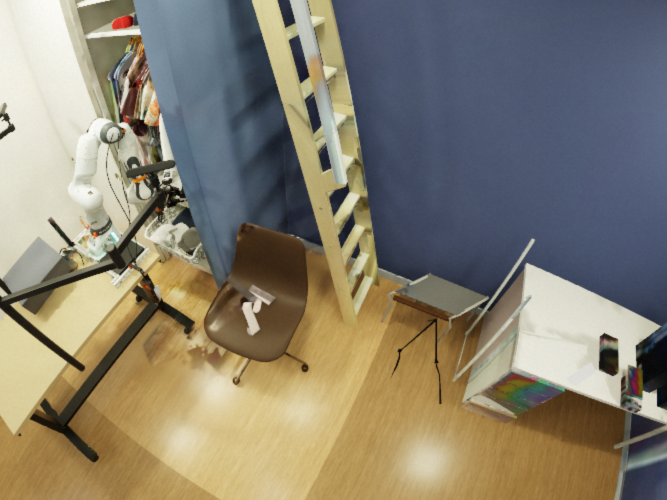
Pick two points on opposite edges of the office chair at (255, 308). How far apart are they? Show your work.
Physical size ≈ 72.7 cm
Edge pixels: (255, 225), (256, 360)
Size in pixels = √((256 − 255)² + (360 − 225)²) = 135 px
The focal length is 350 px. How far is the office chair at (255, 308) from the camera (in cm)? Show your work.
Distance from the camera = focal length × physical size / size in pixels = 350 × 72.7 / 135 = 188.5 cm
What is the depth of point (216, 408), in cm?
204.1
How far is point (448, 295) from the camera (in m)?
2.077
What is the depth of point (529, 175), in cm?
148.3
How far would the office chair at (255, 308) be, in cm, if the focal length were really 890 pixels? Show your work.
Distance from the camera = focal length × physical size / size in pixels = 890 × 72.7 / 135 = 479.3 cm
